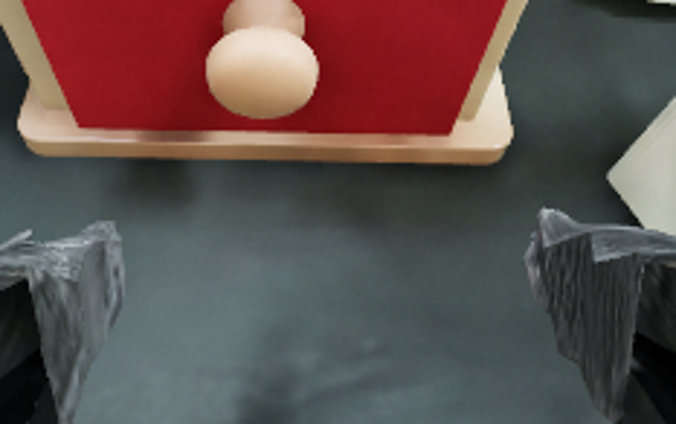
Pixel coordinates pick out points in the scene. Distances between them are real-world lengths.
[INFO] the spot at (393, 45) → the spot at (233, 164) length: 2.5 in
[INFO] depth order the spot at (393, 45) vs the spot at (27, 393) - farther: the spot at (393, 45)
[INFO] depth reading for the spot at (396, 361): 6.4 in
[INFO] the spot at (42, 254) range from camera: 3.0 in
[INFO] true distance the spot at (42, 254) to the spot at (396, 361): 4.2 in
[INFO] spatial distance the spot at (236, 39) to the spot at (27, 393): 3.1 in
